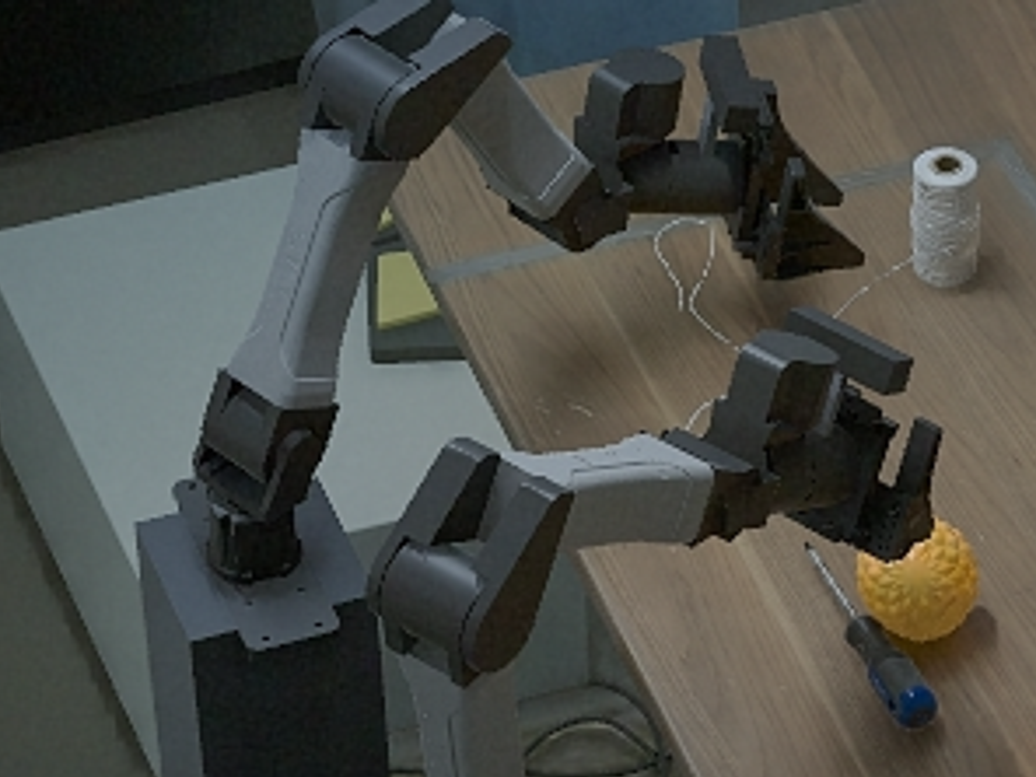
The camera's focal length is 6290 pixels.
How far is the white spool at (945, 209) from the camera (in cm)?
488.7
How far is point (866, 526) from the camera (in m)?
4.281
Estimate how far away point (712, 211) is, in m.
4.671
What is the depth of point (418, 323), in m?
5.706
